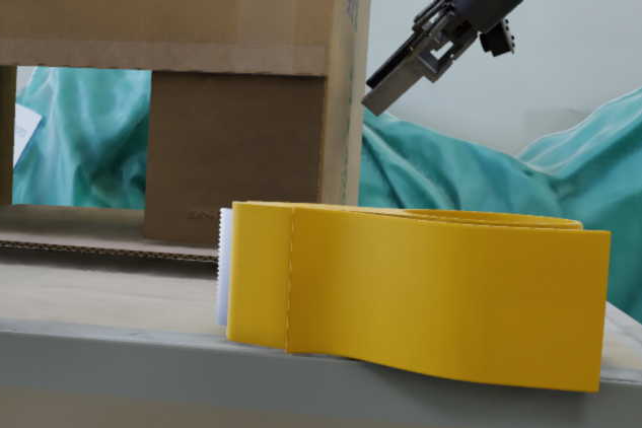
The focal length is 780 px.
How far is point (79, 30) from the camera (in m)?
0.643
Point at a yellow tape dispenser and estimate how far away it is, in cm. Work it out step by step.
Location: (284, 274)
Opposite edges: (218, 274), (605, 307)
Size in the image = √((605 − 218)² + (307 − 274)²) = 388 px
Real size ≈ 15.5 cm
Distance from the camera = focal length × real size / size in the image = 780 × 15.5 / 388 = 31.2 cm
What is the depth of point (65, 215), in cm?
88.3
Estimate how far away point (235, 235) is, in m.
0.326
